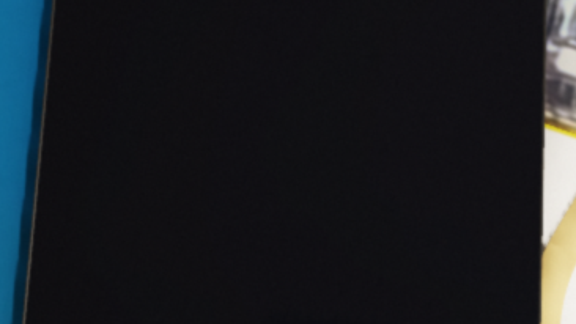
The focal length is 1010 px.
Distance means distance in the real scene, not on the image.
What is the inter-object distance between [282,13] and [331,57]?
0.010m

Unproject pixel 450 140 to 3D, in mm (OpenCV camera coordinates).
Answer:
(25, -3, 152)

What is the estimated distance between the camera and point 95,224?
0.151 m

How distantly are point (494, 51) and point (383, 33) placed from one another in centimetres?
1.7

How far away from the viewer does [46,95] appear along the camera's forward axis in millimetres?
155

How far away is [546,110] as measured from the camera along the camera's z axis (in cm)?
16.1

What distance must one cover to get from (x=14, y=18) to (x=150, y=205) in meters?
0.038

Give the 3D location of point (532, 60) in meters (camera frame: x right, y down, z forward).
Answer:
(0.037, -0.015, 0.154)

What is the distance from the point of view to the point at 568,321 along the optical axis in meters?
0.153

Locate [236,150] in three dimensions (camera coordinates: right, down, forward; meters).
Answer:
(-0.008, -0.002, 0.153)

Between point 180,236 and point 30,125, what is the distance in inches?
1.20

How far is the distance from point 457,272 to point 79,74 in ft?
0.212

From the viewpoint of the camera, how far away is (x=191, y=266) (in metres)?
0.149

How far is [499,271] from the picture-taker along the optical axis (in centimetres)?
14.8

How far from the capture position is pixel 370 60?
15.5cm

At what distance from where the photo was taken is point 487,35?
0.508ft

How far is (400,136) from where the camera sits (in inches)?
5.99
